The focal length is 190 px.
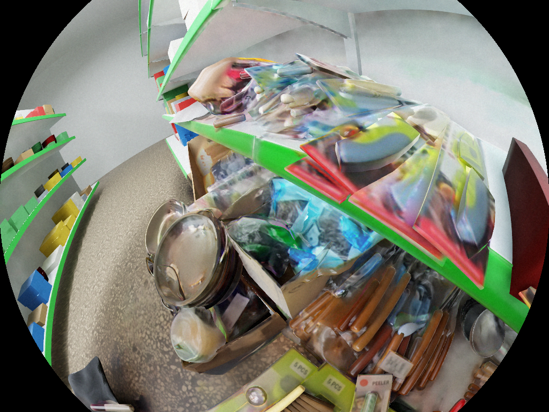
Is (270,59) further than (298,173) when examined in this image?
Yes

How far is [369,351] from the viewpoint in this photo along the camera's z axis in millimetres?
252

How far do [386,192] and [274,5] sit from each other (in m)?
0.317

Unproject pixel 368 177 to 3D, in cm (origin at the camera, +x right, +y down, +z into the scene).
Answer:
(7.4, -2.2, 13.7)

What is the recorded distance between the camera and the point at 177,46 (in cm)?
50.5

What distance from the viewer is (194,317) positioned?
1.105 ft

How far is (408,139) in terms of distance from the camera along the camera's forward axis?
0.144 m

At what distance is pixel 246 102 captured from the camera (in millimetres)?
331

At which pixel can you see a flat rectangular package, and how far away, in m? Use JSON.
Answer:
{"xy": [356, 157], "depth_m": 0.131}

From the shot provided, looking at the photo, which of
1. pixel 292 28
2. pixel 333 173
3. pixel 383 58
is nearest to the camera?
pixel 333 173

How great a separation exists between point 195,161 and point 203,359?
0.918 meters

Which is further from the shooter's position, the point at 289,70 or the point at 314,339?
the point at 314,339

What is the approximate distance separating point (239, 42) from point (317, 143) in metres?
0.592

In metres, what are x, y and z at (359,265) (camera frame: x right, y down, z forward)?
(0.206, 0.145, 0.414)

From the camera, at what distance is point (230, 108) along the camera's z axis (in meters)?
0.381

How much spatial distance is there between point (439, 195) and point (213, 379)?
694mm

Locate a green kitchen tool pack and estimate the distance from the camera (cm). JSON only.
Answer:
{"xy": [292, 360], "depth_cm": 27.7}

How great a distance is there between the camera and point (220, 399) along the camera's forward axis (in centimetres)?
33.9

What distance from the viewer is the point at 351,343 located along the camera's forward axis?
0.282 meters
